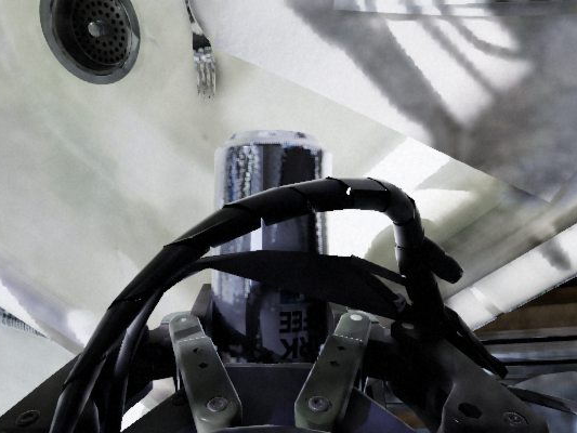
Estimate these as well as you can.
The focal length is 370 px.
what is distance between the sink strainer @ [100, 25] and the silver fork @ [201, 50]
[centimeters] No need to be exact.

Estimated: 12 cm.

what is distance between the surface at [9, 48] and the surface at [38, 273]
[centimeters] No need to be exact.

Estimated: 26 cm.

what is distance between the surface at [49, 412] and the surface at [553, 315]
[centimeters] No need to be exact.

Estimated: 54 cm.

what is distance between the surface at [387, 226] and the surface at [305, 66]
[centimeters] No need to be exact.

Estimated: 14 cm.

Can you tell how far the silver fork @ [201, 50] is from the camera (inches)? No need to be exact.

It's 14 in away.

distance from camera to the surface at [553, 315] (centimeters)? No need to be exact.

Its depth is about 47 cm.

